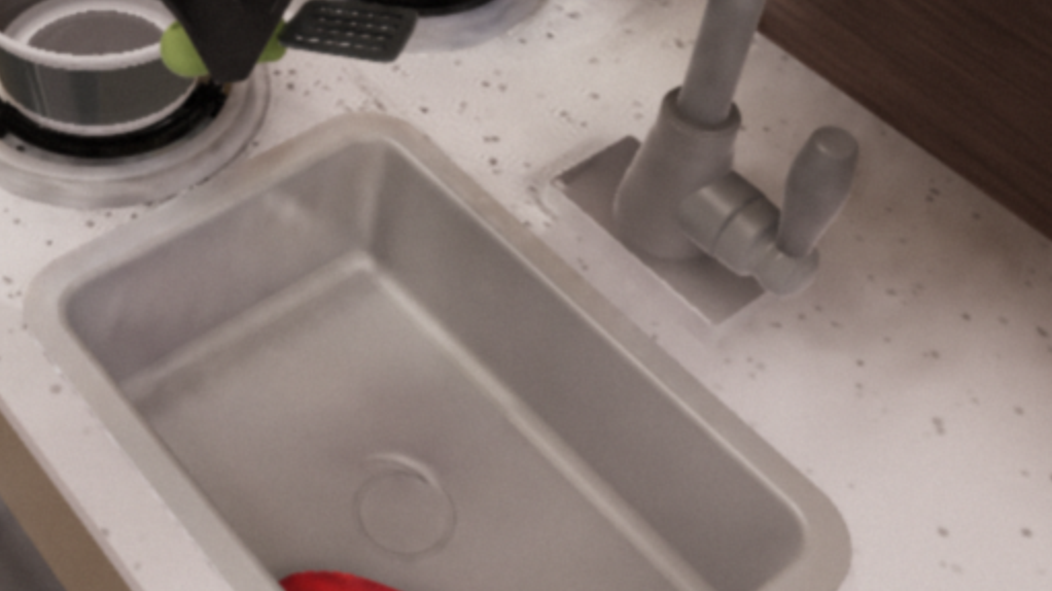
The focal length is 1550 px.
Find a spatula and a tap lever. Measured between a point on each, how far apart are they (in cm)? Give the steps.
Spatula: at (406, 19), depth ~ 51.6 cm
Tap lever: at (816, 176), depth ~ 52.3 cm
Gap across the image ~ 14.8 cm
Depth gap = 52.3 - 51.6 = 0.7 cm
Distance = sqrt(gap across the image**2 + depth gap**2) = sqrt(14.8**2 + 0.7**2) = 14.8 cm
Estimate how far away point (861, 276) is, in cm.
61.3
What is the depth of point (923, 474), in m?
0.547
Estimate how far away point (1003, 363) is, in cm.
58.5
